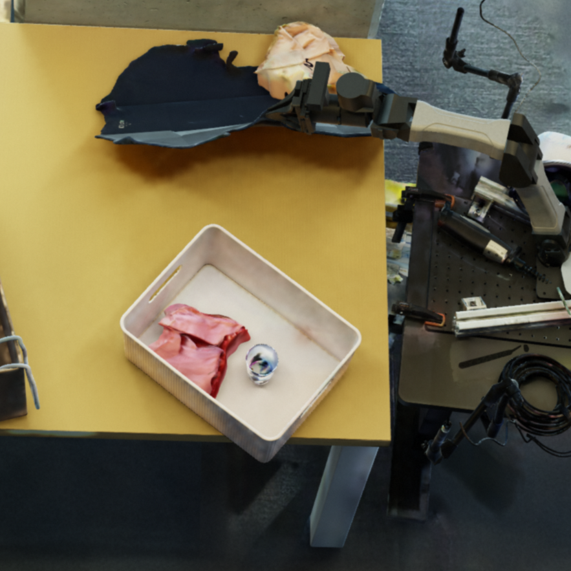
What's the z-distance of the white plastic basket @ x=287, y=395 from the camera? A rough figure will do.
4.5 meters
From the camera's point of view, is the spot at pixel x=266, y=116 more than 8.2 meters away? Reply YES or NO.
NO
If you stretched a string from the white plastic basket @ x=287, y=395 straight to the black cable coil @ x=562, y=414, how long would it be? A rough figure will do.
0.5 meters
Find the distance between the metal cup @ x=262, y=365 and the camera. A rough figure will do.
4.5 meters
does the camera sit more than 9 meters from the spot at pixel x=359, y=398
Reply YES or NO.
NO
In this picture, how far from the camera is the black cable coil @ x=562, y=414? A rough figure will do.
4.5 meters
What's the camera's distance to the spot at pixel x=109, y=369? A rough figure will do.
4.5 meters
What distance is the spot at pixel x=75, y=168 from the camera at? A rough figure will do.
4.6 meters
